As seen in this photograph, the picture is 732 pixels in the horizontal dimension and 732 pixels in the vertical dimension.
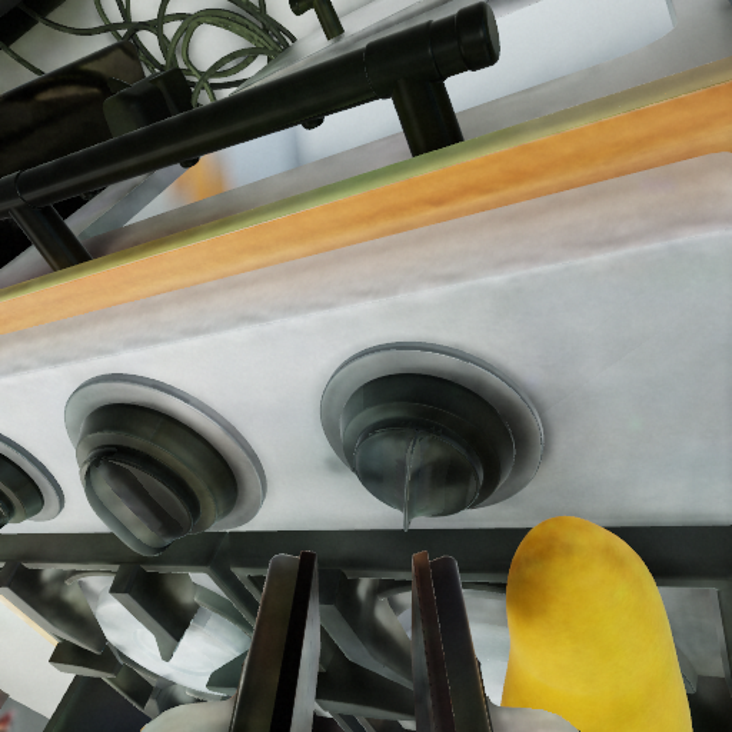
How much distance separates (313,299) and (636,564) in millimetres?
77

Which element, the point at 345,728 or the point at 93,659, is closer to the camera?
the point at 345,728

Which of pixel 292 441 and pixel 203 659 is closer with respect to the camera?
pixel 292 441

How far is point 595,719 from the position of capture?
108 mm

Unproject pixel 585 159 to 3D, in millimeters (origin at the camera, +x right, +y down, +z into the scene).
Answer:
(37, -35, 106)

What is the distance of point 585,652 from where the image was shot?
9.8 centimetres

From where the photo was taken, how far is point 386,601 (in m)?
0.187

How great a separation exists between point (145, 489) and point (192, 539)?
48 mm

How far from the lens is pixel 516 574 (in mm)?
100

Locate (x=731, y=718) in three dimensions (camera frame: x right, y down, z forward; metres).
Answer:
(0.094, 0.091, 0.160)

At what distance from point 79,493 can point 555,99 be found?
0.195 meters

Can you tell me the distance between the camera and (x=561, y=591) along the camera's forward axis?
3.66 inches

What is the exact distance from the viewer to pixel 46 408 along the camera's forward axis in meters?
0.179

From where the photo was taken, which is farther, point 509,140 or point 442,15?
point 442,15

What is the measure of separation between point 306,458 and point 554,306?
77mm

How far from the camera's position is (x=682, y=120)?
0.098 m

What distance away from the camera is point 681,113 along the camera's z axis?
0.318 feet
